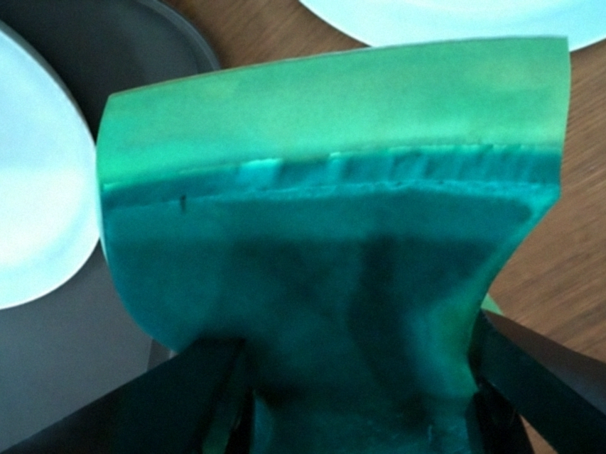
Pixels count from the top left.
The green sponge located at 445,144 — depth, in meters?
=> Its depth is about 0.107 m.
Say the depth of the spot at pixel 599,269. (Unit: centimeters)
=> That's 39.9 cm.
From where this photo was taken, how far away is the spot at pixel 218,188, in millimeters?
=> The depth is 103 mm.
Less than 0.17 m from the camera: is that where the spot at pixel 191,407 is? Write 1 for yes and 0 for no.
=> 1
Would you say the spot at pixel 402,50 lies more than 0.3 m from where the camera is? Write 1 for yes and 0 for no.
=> 0
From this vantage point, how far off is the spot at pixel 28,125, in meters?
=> It's about 0.341 m away.
